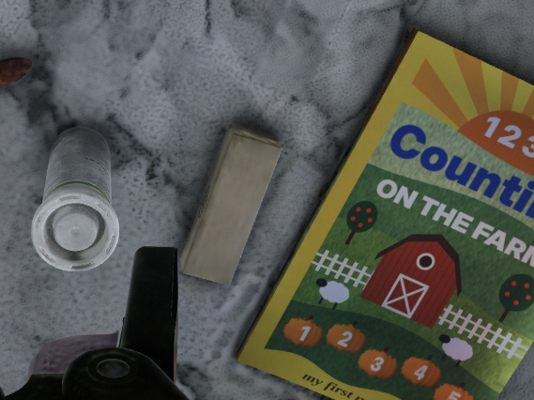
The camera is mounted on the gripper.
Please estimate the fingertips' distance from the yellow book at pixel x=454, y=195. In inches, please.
12.5 inches
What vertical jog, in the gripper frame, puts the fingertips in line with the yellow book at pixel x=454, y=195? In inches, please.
down: 3.5 inches
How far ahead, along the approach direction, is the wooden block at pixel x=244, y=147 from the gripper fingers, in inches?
10.7 inches
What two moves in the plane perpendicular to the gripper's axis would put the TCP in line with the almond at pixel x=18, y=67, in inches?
left: 4.1 inches and down: 0.8 inches
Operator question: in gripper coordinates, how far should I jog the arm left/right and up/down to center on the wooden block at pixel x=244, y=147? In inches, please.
left: 0.1 inches and down: 2.4 inches
